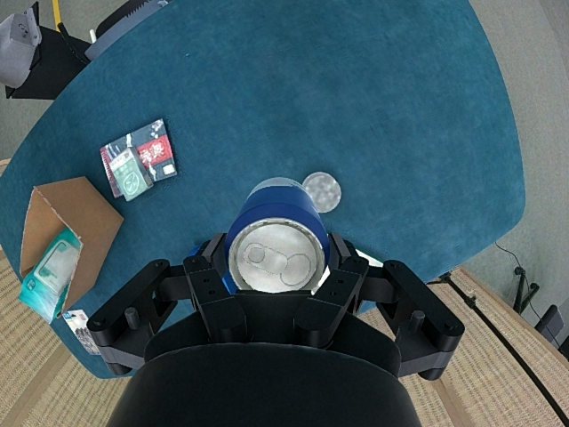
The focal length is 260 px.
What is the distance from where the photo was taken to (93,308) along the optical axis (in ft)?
1.63

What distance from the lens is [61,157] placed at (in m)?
0.39

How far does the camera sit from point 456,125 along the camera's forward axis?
0.38 meters

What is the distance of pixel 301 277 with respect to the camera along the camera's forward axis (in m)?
0.15

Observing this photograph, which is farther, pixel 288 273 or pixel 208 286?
pixel 288 273

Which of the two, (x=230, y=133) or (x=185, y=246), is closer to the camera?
(x=230, y=133)

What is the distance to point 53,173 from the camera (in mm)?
397

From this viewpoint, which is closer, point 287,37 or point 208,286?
point 208,286

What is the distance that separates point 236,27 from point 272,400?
1.480 feet

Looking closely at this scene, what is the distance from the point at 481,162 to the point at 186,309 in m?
0.67

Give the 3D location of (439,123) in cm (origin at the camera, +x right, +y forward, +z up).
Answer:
(27.2, 37.6, 15.8)

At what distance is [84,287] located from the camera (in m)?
0.42

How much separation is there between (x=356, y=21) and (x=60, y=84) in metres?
0.74

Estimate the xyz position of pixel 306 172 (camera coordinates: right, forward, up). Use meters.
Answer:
(0.035, 0.404, 0.066)

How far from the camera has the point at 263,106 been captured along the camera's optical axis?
374 millimetres

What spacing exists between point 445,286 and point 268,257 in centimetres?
143.1

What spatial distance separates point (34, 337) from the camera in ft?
2.08
